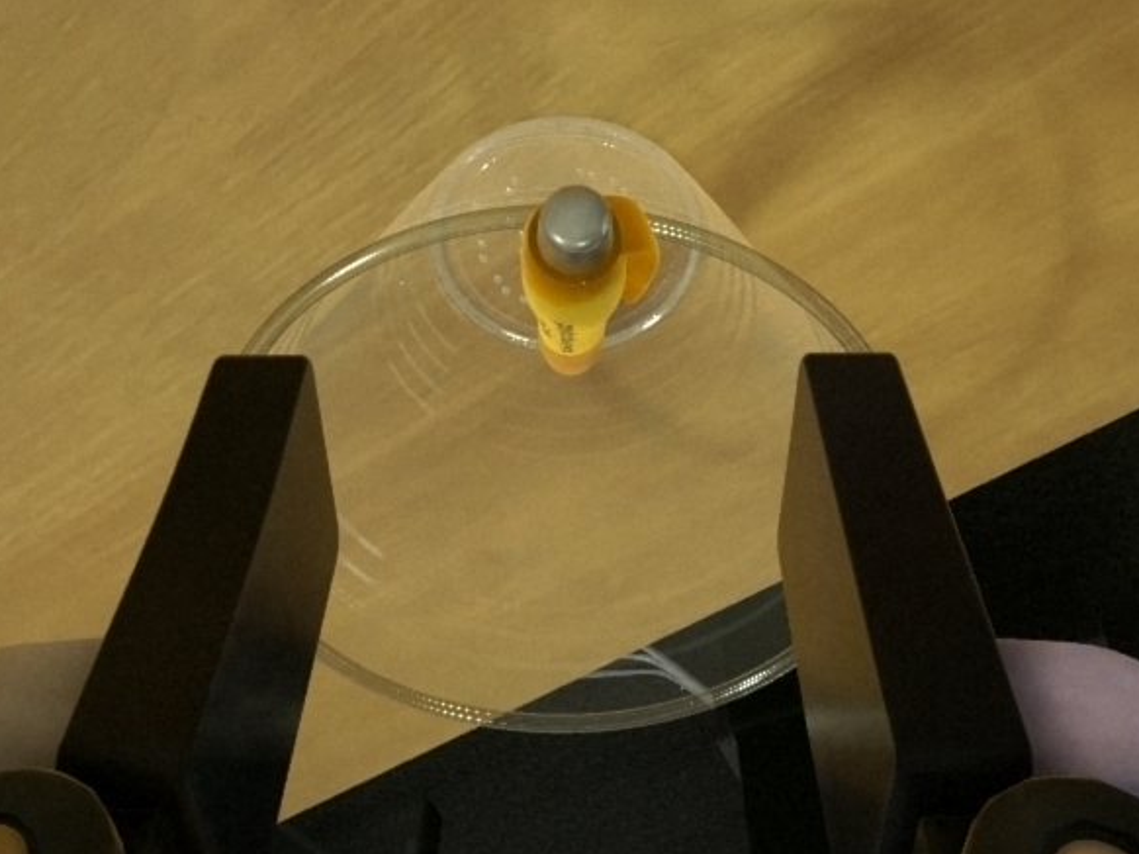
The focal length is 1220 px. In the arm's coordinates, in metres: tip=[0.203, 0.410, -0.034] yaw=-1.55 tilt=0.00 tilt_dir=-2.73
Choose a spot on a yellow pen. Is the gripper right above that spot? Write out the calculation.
Yellow pen: at (574, 302)
Spot straight below the gripper: (563, 299)
Offset right in the picture: about 0.001 m
Offset up in the picture: about -0.001 m
Picture right, in the arm's axes = (cos(yaw), sin(yaw)) = (cos(-1.55), sin(-1.55)) = (0.021, -1.000)
Picture up, in the arm's axes = (-sin(yaw), cos(yaw)) = (1.000, 0.021)
Move = offset right * picture right + offset up * picture up = 0.001 * (0.021, -1.000) + (-0.001) * (1.000, 0.021) = (-0.001, -0.001) m
Target = tip + move = (0.203, 0.410) + (-0.001, -0.001) = (0.202, 0.409) m
Length of the move = sqrt((-0.001)^2 + (-0.001)^2) = 0.001 m
Lined up (within 0.02 m)? 0.001 < 0.02, so yes
